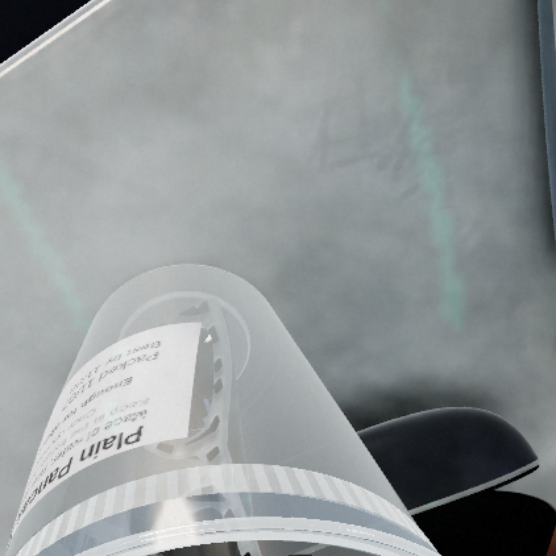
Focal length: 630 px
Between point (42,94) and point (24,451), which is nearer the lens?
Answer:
point (42,94)
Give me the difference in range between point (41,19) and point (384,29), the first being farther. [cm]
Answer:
39.6
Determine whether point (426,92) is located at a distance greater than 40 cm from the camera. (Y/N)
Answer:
N.
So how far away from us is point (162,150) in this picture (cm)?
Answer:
20.5
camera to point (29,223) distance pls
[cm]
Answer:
20.7
